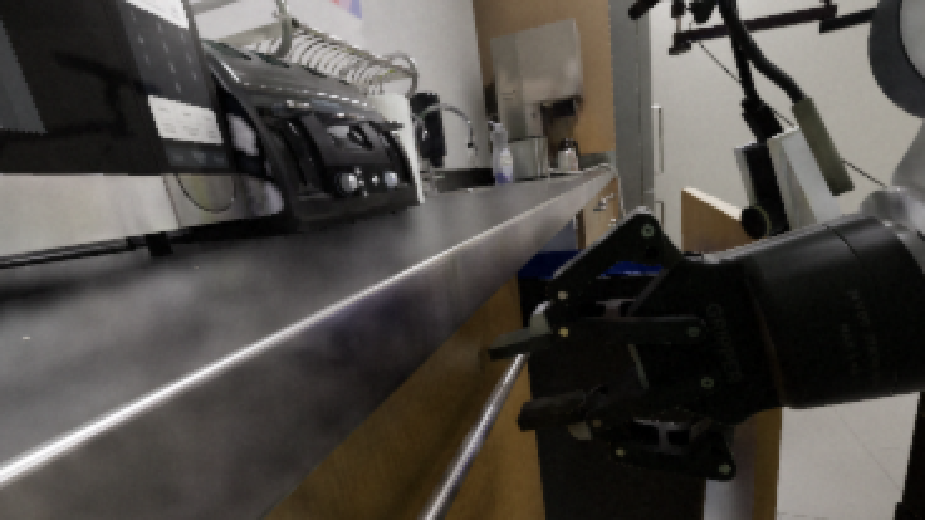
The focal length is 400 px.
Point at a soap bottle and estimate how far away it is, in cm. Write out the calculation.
Position in the image: (506, 177)
Edge pixels: (498, 123), (504, 185)
Apparent size = √((504 − 498)² + (185 − 123)²) = 62 px
True size ≈ 26.2 cm
Depth = focal length × true size ÷ apparent size = 400 × 26.2 ÷ 62 = 169.0 cm
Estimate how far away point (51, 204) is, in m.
0.220
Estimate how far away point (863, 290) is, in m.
0.140
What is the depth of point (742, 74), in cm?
21.1
